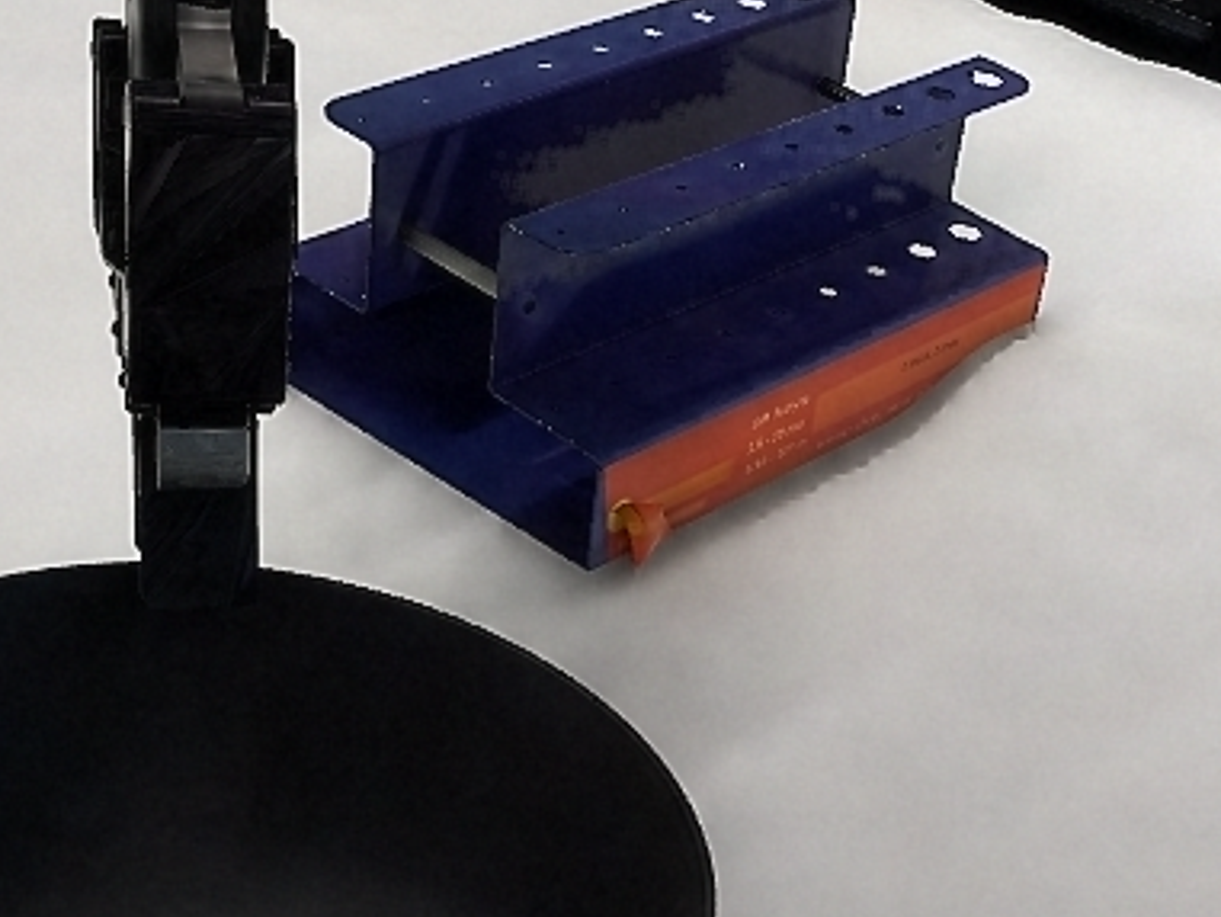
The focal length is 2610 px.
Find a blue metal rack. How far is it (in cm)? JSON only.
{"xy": [600, 283], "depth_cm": 66.0}
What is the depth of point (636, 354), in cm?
67.1
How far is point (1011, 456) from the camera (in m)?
0.720
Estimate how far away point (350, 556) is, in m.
0.636
